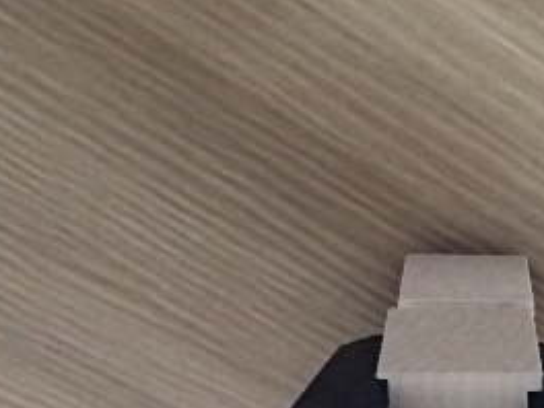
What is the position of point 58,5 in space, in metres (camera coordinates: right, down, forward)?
(-0.044, -0.042, 0.223)

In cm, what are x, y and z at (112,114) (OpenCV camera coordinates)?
(-3.4, -2.0, 22.8)

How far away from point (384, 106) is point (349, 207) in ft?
0.082

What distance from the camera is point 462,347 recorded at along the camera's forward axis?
6.85 inches

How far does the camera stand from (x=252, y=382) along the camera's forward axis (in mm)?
241

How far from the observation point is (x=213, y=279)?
0.770 feet

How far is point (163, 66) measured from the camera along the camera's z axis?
0.222 m

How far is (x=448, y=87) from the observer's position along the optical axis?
211mm

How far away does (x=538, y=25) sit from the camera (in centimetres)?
20.3

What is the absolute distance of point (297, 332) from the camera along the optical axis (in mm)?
235

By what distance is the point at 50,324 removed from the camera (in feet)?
0.809
